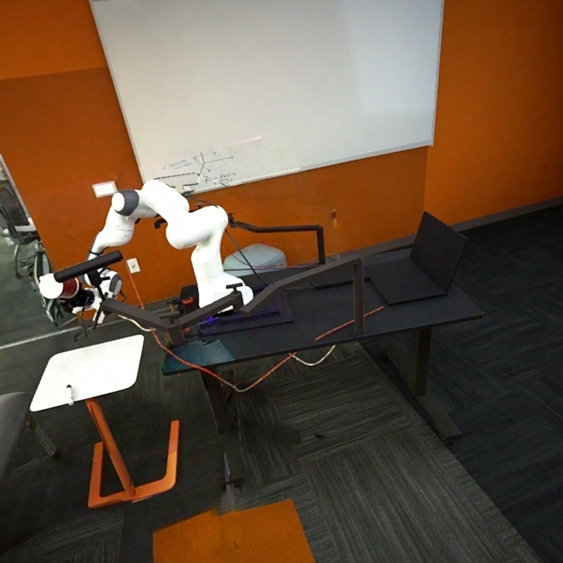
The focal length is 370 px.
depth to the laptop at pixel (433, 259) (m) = 1.60
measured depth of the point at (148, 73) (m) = 2.43
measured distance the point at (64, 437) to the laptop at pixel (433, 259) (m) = 2.19
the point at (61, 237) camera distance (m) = 2.71
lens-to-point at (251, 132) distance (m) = 2.78
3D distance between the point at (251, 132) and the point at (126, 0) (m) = 1.06
